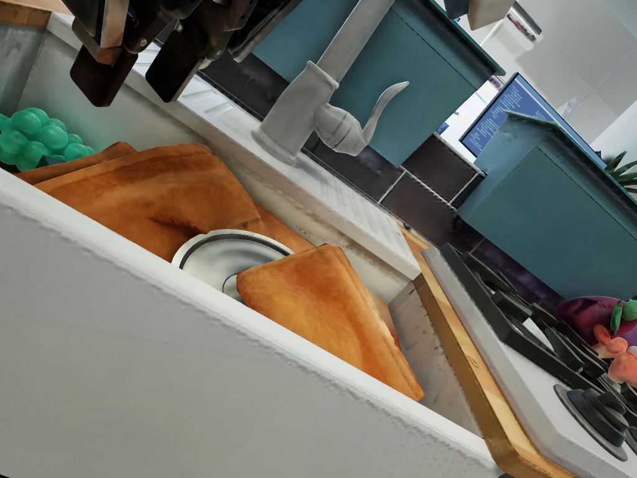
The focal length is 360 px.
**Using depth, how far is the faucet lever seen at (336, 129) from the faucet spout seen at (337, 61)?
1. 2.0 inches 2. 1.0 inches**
1

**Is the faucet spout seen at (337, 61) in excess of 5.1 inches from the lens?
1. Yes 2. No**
1

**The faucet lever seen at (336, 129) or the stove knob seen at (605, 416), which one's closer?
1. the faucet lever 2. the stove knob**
2

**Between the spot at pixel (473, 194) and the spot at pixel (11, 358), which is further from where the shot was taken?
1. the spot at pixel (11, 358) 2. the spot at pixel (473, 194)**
2

